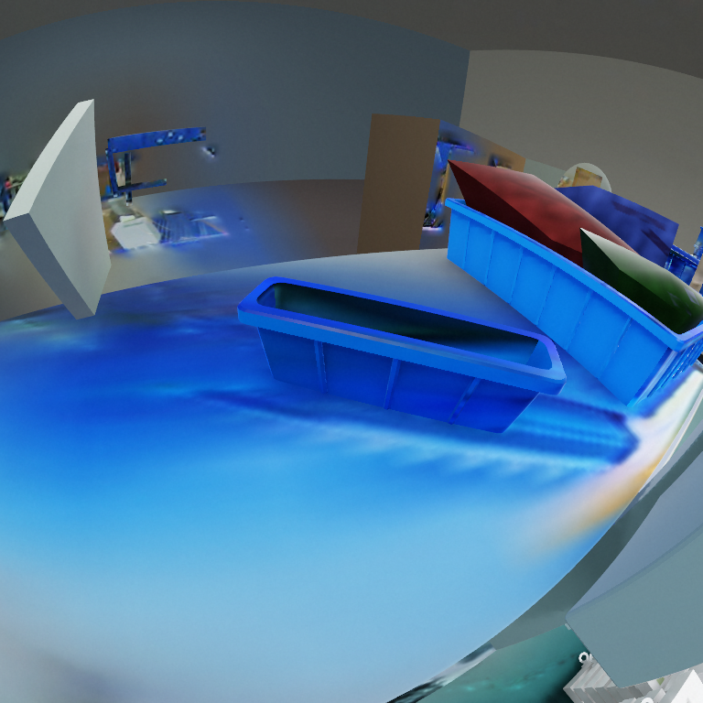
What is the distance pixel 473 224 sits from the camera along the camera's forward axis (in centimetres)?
28.9

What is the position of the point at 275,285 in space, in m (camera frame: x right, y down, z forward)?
(-0.036, -0.031, 0.163)

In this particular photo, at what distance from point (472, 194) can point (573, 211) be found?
9.1 centimetres

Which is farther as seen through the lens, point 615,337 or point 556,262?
point 556,262

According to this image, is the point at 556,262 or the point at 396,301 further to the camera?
the point at 556,262

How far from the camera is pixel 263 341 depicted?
15.8cm

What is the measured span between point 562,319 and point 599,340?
34 mm

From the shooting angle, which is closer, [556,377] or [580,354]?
[556,377]

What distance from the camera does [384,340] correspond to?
133mm

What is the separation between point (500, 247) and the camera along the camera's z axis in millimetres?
265

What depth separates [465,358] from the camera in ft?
0.422

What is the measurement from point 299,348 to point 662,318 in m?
0.226

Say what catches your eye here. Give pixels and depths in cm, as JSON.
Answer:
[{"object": "blue bin", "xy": [353, 335], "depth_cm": 13.5}]

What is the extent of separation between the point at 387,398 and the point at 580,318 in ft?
0.497

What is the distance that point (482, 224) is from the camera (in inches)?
10.93

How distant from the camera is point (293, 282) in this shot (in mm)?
165

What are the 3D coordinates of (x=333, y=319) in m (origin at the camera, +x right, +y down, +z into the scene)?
(-0.008, -0.015, 0.167)

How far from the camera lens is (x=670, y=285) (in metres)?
0.170
